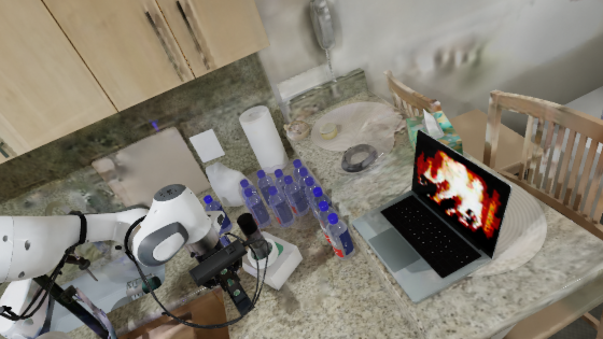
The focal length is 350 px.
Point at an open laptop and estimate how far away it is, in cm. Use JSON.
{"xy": [429, 222], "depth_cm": 98.5}
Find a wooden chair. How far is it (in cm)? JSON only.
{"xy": [576, 307], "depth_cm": 97.9}
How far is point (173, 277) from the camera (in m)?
1.32
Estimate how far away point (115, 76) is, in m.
1.12
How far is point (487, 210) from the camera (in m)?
0.82
